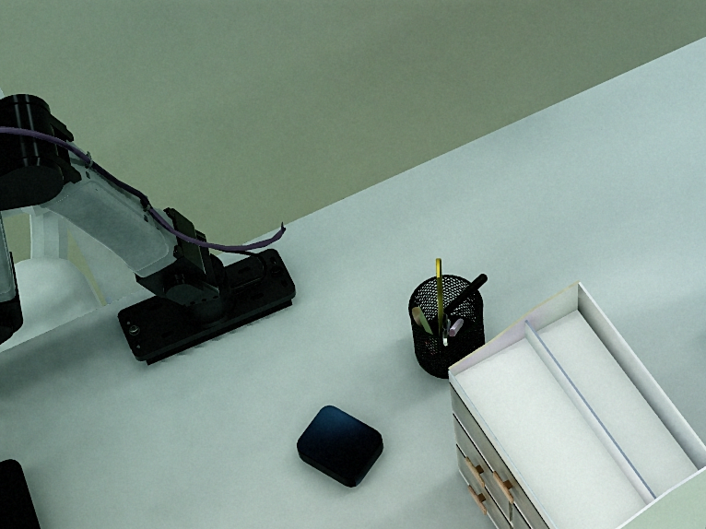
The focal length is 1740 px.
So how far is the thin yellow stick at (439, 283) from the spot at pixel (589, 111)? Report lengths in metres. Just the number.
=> 0.36
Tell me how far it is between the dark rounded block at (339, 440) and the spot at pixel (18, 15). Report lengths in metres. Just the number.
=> 1.65
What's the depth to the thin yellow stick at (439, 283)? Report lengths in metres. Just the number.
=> 1.90
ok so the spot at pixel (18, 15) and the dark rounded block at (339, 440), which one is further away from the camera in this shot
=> spot at pixel (18, 15)
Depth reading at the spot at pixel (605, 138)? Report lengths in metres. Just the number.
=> 2.10
